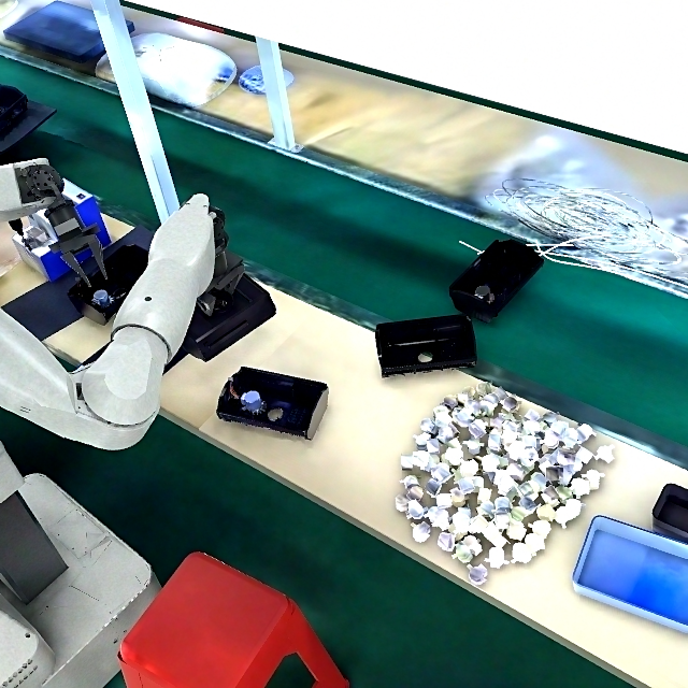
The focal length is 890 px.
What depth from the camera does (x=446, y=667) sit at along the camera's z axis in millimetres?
2069

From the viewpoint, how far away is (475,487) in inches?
59.28

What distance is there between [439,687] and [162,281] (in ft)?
4.023

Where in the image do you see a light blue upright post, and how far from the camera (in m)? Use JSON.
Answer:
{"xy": [152, 157], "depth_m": 1.904}

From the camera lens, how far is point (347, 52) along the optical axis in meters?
1.344

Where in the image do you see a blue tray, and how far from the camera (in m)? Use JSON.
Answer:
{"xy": [641, 584], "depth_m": 1.376}

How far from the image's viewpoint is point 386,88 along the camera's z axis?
2453 mm

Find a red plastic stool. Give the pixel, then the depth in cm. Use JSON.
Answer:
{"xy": [199, 614], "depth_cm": 172.8}

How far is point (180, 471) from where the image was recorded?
2.539 m

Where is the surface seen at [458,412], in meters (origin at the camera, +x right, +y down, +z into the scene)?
(0.206, 0.123, 1.596)

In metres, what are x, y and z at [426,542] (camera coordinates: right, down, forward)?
(0.136, 0.329, 1.470)

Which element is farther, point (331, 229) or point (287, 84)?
point (287, 84)

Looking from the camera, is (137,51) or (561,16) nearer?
(561,16)

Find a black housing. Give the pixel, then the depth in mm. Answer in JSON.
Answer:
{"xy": [456, 345], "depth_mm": 1745}

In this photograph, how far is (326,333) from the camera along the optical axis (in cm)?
182.6

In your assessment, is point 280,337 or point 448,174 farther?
point 448,174

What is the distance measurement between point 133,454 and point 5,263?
743mm

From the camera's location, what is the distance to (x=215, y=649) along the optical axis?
5.493 ft

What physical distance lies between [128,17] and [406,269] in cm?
158.4

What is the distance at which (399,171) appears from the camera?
218.4 cm

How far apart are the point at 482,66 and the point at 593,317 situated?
0.686 m
